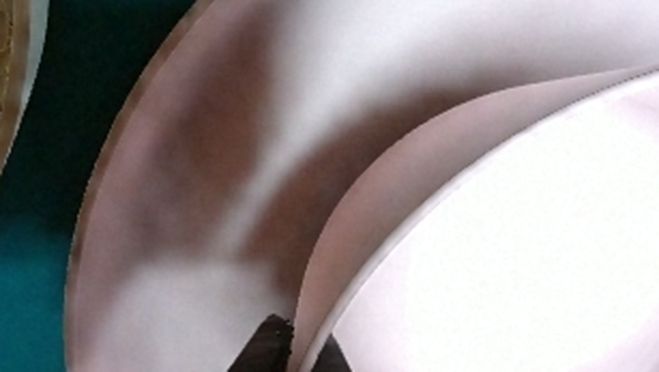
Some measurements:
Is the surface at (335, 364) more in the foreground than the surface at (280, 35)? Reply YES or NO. YES
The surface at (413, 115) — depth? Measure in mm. 109mm
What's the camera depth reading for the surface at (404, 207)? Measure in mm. 64mm
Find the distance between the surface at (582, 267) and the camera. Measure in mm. 126mm
